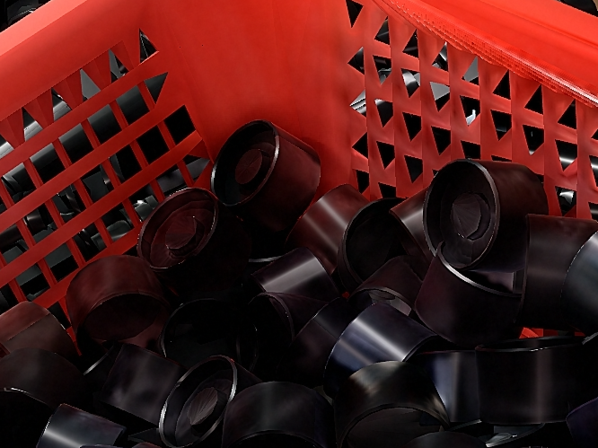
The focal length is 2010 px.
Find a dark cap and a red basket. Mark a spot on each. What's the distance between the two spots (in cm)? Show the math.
Dark cap: pixel (259, 154), depth ≈ 51.1 cm
Red basket: pixel (247, 22), depth ≈ 51.3 cm
Offset in the image plane ≈ 3.4 cm
Depth offset = 51.3 - 51.1 = 0.2 cm
Total distance = sqrt(offset in the image plane^2 + depth offset^2) = sqrt(3.4^2 + 0.2^2) = 3.4 cm
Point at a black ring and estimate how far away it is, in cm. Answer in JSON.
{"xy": [295, 426], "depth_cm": 42.7}
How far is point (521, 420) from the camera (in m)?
0.41
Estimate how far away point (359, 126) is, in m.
0.51
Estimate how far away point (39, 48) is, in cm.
49.2
